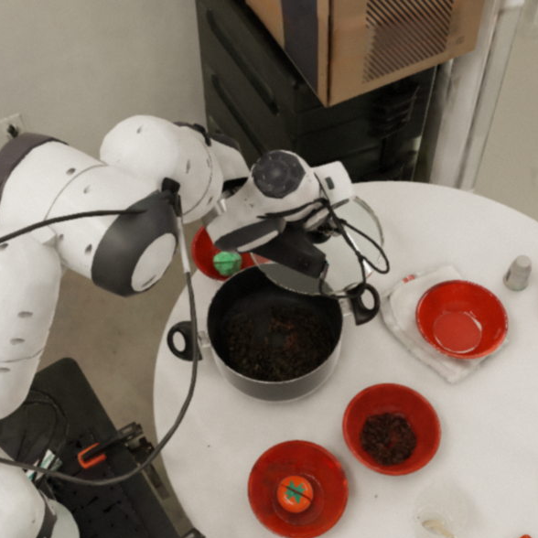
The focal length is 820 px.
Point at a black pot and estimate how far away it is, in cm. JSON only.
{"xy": [237, 299], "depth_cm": 157.2}
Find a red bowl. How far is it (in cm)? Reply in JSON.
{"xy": [453, 330], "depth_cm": 152.6}
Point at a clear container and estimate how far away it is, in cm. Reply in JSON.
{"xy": [450, 501], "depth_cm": 131.7}
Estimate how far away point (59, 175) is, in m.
0.810
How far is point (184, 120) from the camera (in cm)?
254.7
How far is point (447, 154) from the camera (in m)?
2.044
